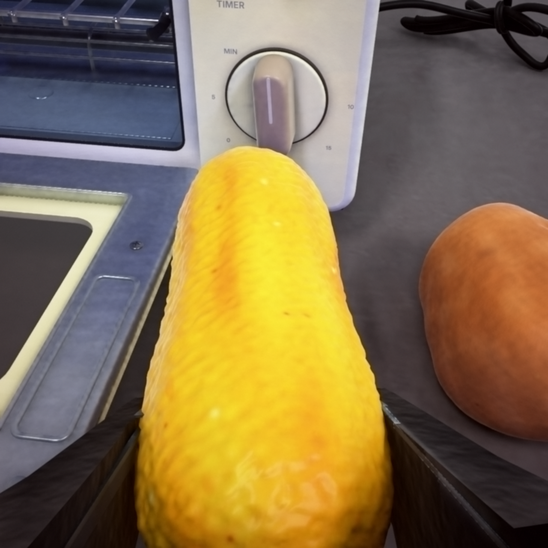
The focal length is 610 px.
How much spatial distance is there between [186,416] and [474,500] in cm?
4.7

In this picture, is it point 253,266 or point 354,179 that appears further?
point 354,179

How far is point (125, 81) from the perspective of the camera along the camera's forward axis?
31.7cm

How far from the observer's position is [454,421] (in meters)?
0.216

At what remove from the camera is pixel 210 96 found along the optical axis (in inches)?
8.95

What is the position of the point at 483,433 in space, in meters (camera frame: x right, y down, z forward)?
(0.073, 0.055, 0.213)

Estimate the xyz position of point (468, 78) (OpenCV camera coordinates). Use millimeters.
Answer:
(132, -133, 418)

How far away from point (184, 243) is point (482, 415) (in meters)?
0.111

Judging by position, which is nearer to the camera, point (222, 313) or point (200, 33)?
point (222, 313)

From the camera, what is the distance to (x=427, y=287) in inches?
9.04

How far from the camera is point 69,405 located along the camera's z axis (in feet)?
0.517

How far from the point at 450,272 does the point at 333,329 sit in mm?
106

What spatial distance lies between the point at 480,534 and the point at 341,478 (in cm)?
2.2

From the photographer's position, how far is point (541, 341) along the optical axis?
0.178 m

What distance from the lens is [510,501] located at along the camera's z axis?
0.085 meters

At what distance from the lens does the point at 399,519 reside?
0.115 meters

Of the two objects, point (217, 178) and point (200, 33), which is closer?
point (217, 178)
